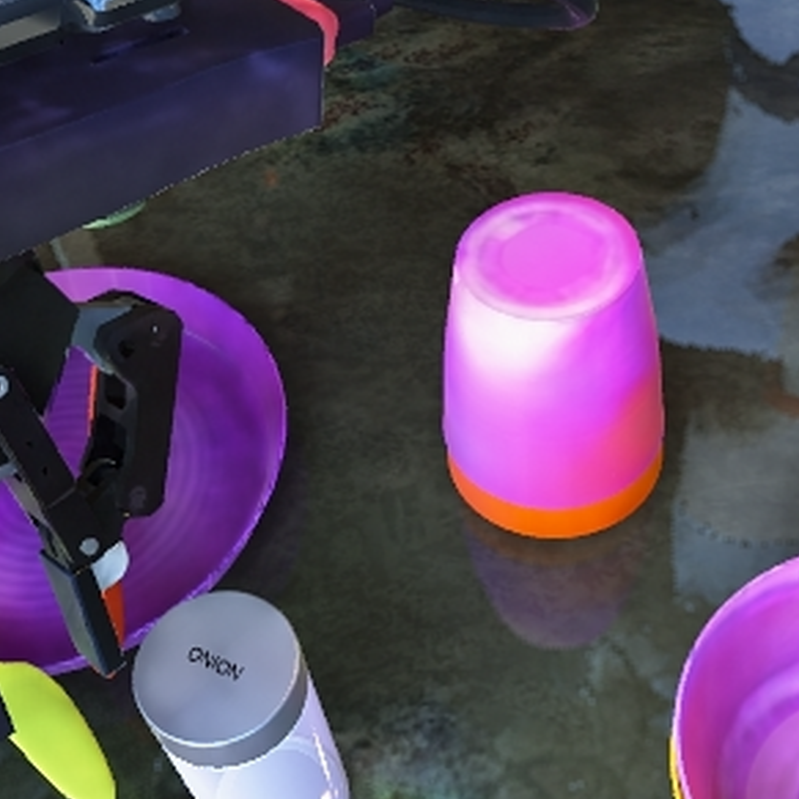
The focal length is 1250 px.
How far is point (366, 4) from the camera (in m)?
0.261
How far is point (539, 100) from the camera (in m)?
0.578
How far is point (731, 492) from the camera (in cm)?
43.1
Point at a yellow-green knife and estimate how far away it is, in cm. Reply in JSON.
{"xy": [50, 707], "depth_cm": 38.4}
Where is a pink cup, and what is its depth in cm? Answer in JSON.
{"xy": [586, 339], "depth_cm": 36.5}
